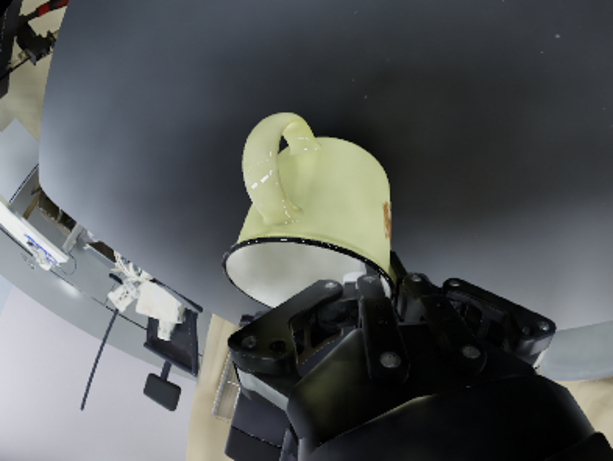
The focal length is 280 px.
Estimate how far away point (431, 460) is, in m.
0.031
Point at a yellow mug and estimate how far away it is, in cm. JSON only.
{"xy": [343, 211], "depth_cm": 12.8}
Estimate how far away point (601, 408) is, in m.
0.363
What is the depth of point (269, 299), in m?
0.182
